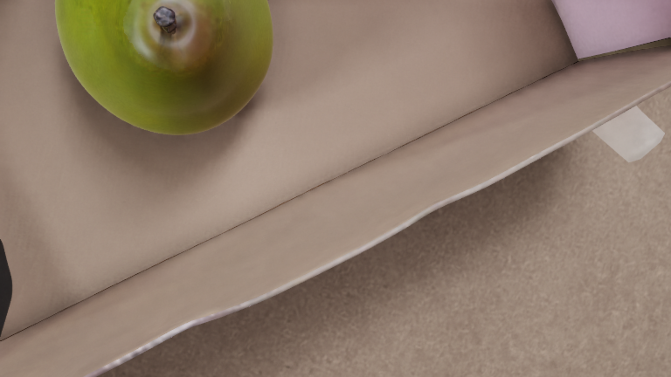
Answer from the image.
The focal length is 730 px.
the camera and point (x=592, y=144) more than 20 cm apart? Answer yes or no. yes
What distance is point (x=274, y=120) from the camera at? Answer in cm. No need to be exact. Digits only. 30
How far back from the lens is point (x=134, y=80)? Answer in cm. No need to be exact. Digits only. 22
Who is nearer to the camera, point (x=579, y=72) or point (x=667, y=346)? point (x=579, y=72)
How far from the camera would you say point (x=196, y=327) is? Answer in cm. No need to be exact. Digits only. 30
